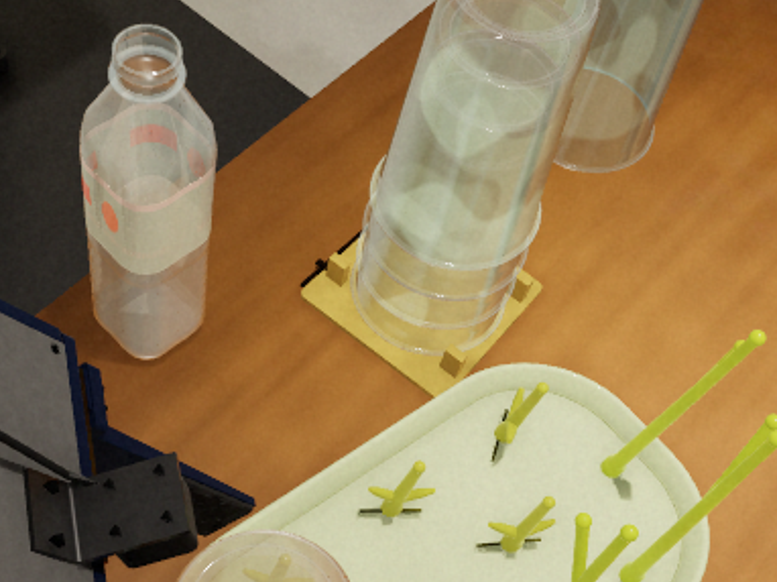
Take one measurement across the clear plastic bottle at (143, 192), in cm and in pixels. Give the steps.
Real span ≈ 6.4 cm
Edge pixels: (83, 192), (213, 192)
Span in the image = 213 - 83 = 130 px
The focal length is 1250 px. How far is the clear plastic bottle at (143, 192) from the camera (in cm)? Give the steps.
Depth = focal length × real span / span in the image = 1250 × 6.4 / 130 = 61.5 cm
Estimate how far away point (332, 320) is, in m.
0.748
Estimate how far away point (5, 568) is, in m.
0.345
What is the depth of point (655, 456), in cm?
69.3
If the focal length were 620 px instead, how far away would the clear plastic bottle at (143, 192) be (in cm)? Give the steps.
Depth = focal length × real span / span in the image = 620 × 6.4 / 130 = 30.5 cm
